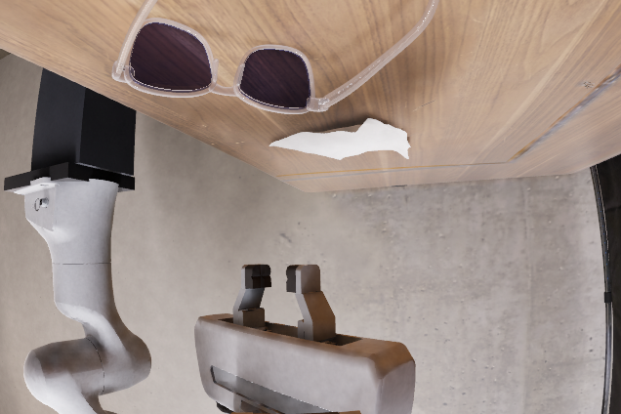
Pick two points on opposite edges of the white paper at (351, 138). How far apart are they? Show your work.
Actual span: about 17.1 cm
Endpoints: (279, 140), (407, 138)
Span in the image = sqrt((407 - 279)^2 + (140 - 138)^2) = 128 px
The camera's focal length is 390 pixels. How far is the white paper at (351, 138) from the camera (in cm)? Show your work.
Depth = focal length * actual span / span in the image = 390 * 17.1 / 128 = 52.1 cm
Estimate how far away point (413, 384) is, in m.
0.199
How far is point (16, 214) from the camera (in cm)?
138.5
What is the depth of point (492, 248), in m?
0.876
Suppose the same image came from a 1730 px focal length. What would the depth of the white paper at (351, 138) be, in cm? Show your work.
Depth = focal length * actual span / span in the image = 1730 * 17.1 / 128 = 231.1 cm
